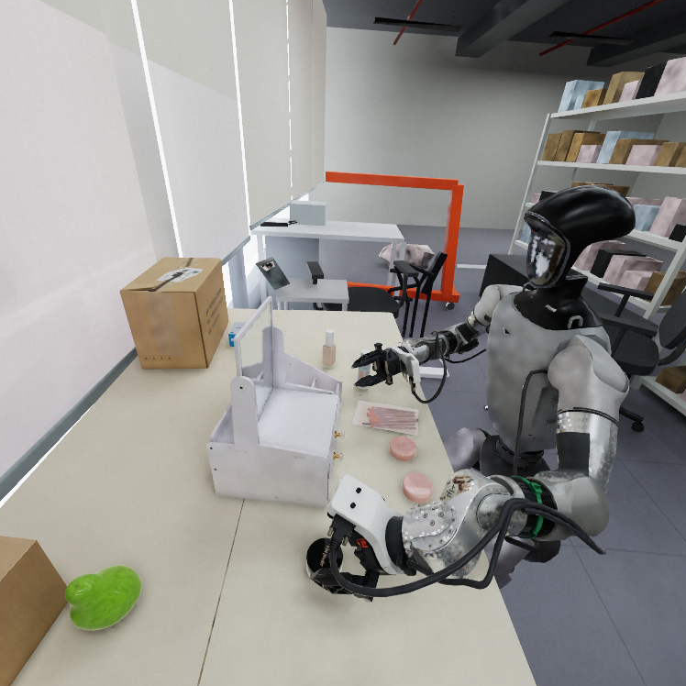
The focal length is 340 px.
The estimated depth of the white makeup organizer at pixel x=301, y=404 from the camera is 62.8 cm.
As the crow flies, the green pear at pixel x=112, y=586 to the round pink disc at pixel x=400, y=444 is 49.0 cm.
The round pink disc at pixel x=400, y=444 lies at roughly 69.0 cm from the camera.
Measured from the camera, the closer of the large brown cardboard box at pixel x=182, y=326 and the green pear at pixel x=112, y=586 is the green pear.
Relative to the camera, pixel x=580, y=672 sits at a depth of 101.1 cm.
